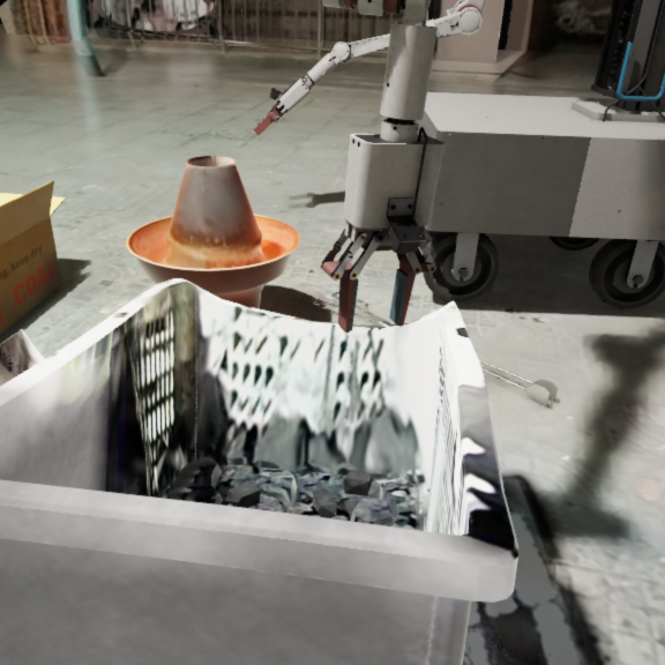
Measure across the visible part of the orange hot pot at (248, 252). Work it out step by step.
True size: about 21.7 cm
Opposite edges: (175, 206), (271, 281)
Size in the image = sqrt((271 - 175)^2 + (281 - 206)^2) = 122 px
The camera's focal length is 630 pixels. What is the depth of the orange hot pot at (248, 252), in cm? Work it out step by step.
Depth = focal length * true size / size in the image = 630 * 21.7 / 122 = 112.1 cm
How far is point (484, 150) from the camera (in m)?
1.179
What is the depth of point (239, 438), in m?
0.834
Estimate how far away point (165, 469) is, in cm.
76.5
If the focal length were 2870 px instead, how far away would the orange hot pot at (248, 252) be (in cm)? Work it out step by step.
Depth = focal length * true size / size in the image = 2870 * 21.7 / 122 = 510.5 cm
